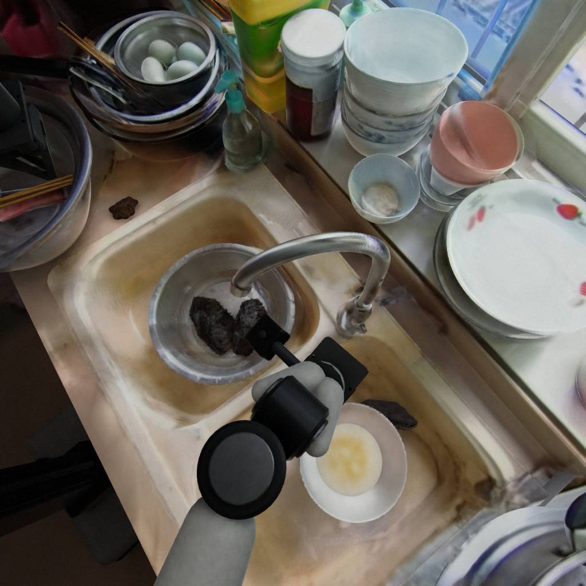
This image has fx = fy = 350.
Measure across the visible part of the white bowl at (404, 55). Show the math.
Real span ≈ 15.4 cm
Edges: (345, 61), (465, 61)
Span in the image = 465 - 345 = 120 px
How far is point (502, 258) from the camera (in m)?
0.46
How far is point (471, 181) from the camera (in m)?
0.47
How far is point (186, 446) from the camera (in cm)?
51.9
